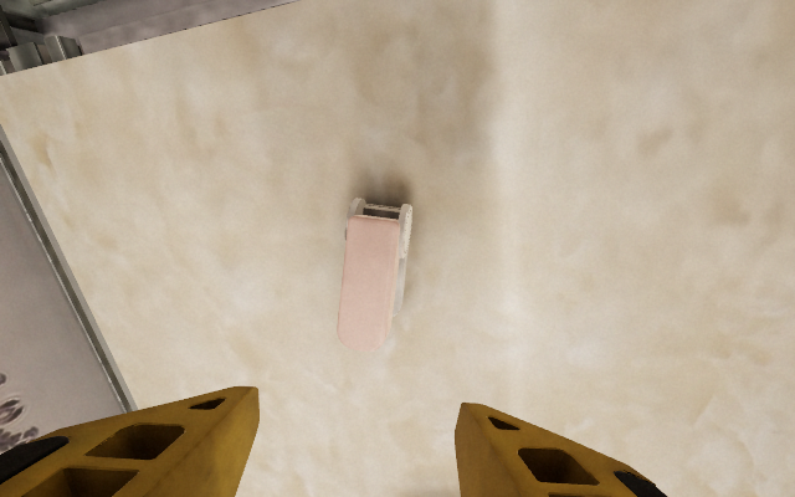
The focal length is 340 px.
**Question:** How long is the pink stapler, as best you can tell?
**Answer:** Physically, the pink stapler is about 2.7 inches in length.

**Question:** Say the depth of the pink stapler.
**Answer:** The camera is separated from the pink stapler by 5.9 inches.

